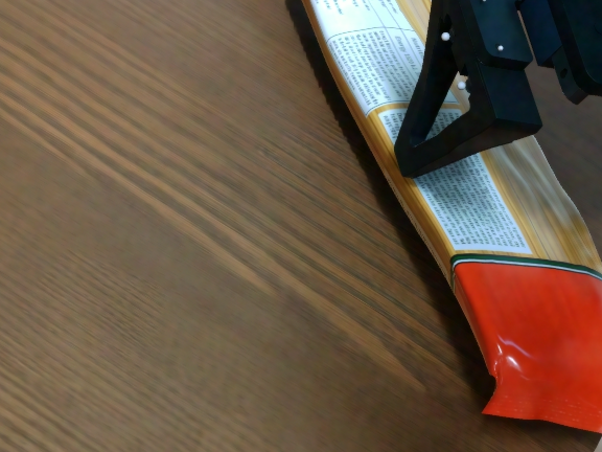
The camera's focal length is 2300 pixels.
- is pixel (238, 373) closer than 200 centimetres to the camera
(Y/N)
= Y.
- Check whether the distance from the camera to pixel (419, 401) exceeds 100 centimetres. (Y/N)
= N.
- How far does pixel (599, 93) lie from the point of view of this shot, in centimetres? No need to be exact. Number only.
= 76
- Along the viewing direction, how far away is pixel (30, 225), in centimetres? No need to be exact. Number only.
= 77
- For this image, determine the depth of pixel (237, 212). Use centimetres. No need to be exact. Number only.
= 82
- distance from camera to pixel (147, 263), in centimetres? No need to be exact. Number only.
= 78
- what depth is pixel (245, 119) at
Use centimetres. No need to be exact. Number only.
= 87
